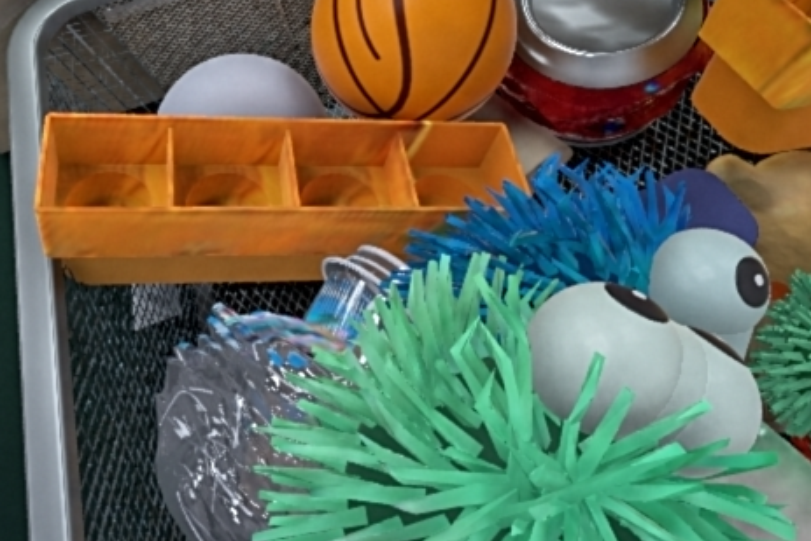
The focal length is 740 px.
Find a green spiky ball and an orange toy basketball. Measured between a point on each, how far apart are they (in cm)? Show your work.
Green spiky ball: pixel (570, 531), depth ≈ 10.6 cm
Orange toy basketball: pixel (391, 37), depth ≈ 19.3 cm
Gap across the image ≈ 8.9 cm
Depth gap = 19.3 − 10.6 = 8.7 cm
Total distance = √(gap across the image² + depth gap²) = √(8.9² + 8.7²) = 12.4 cm
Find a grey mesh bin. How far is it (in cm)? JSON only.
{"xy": [51, 366], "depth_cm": 17.6}
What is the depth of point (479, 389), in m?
0.123
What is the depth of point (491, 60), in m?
0.200
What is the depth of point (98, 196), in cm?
21.0
